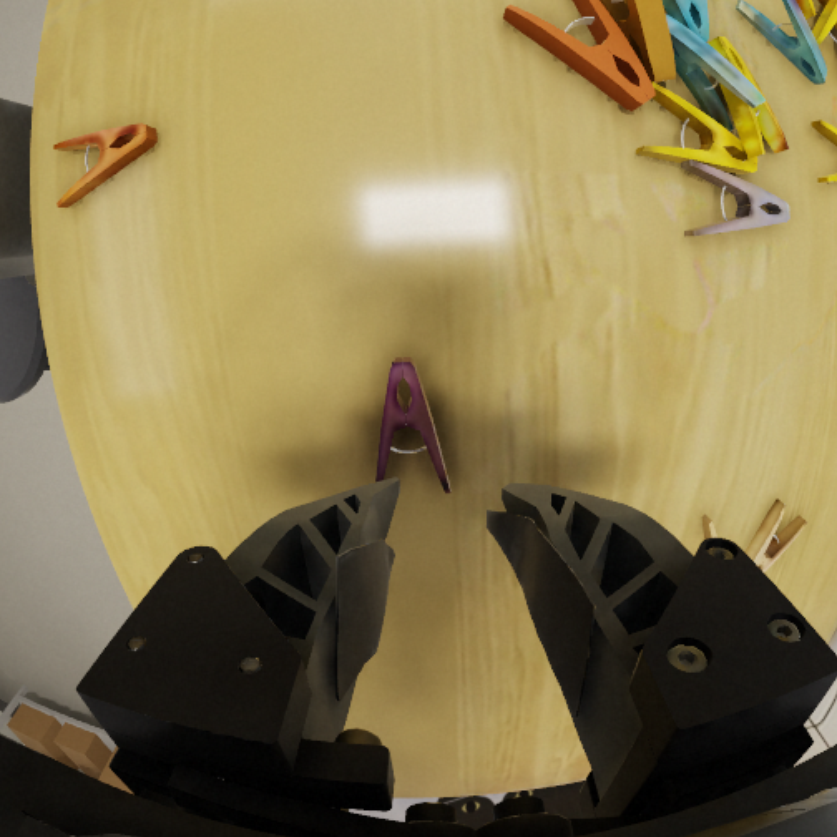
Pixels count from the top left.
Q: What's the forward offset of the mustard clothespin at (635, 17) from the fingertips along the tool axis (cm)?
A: 4.0 centimetres from the fingertips.
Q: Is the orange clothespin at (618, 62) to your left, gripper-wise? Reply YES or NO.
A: NO
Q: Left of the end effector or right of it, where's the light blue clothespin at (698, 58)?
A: right
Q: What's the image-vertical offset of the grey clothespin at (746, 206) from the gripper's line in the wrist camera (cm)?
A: Just 9.7 centimetres up.
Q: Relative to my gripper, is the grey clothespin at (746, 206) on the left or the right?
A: Right, judging by the image.
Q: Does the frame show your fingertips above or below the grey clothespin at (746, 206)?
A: The fingertips appear below the grey clothespin at (746, 206) in the frame.
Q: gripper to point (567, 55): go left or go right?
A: For point (567, 55), it's right.
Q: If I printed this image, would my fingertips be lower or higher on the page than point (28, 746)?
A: The fingertips are higher in the image.
